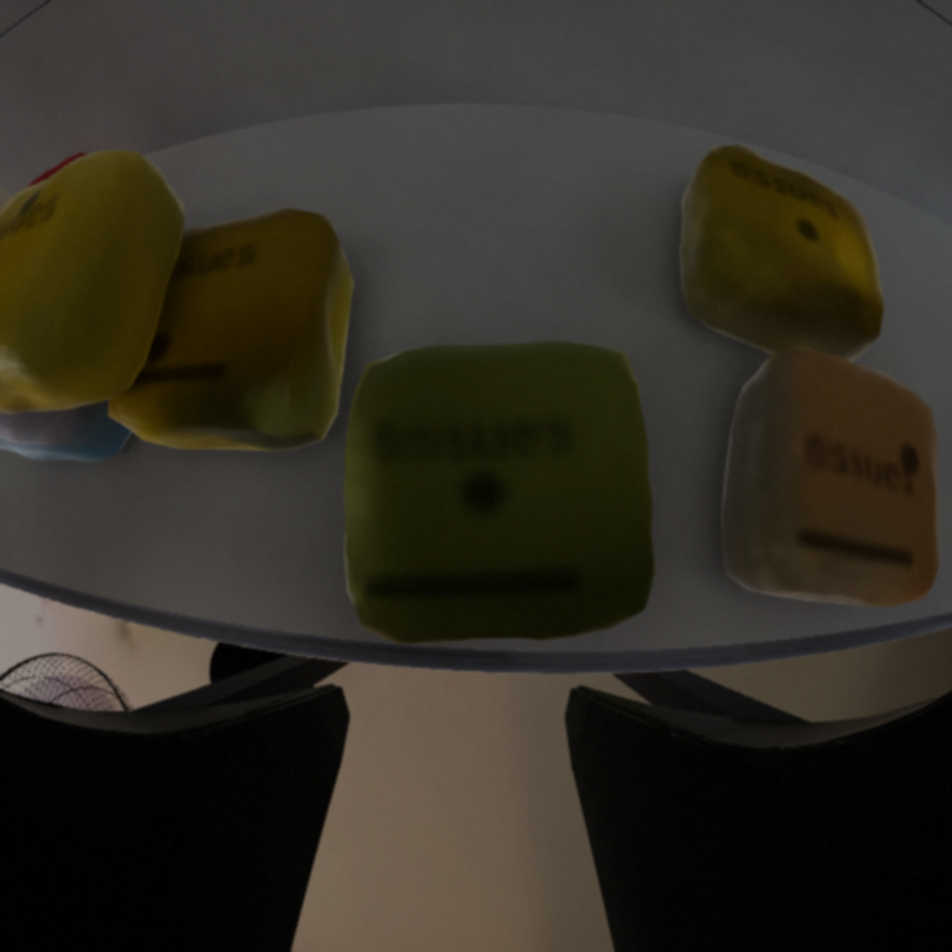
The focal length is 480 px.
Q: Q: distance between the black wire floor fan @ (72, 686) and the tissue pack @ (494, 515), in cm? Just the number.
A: 67.0
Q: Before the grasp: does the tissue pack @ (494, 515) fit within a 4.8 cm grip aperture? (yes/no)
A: No.
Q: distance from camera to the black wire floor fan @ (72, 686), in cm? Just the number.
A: 43.6
